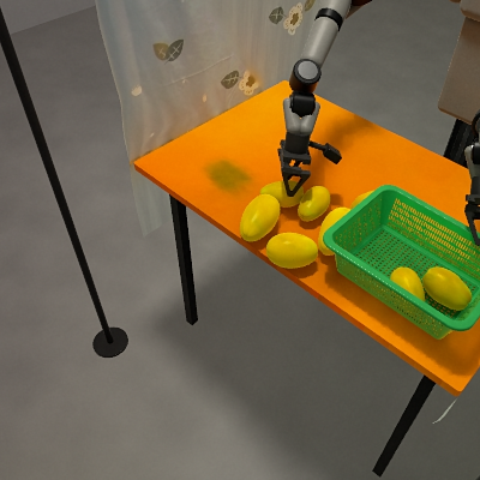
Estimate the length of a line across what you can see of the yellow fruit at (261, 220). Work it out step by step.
Actual size ≈ 7.7 cm
Edges: (247, 206), (271, 230)
Size in the image = √((271 − 247)² + (230 − 206)²) = 34 px
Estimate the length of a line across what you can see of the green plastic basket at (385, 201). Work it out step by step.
Actual size ≈ 24.7 cm
Edges: (384, 303), (445, 213)
Size in the image = √((445 − 384)² + (303 − 213)²) = 109 px
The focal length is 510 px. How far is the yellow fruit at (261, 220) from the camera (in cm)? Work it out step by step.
Depth = focal length × actual size ÷ size in the image = 510 × 7.7 ÷ 34 = 115.5 cm
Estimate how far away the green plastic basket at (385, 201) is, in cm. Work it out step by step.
Depth = focal length × actual size ÷ size in the image = 510 × 24.7 ÷ 109 = 115.6 cm
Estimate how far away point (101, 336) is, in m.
1.81
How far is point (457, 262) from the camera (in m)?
1.14
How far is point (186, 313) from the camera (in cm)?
185.3
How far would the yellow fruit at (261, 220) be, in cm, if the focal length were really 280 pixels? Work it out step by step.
Depth = focal length × actual size ÷ size in the image = 280 × 7.7 ÷ 34 = 63.4 cm
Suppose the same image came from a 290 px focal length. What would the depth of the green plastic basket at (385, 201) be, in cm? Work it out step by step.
Depth = focal length × actual size ÷ size in the image = 290 × 24.7 ÷ 109 = 65.7 cm
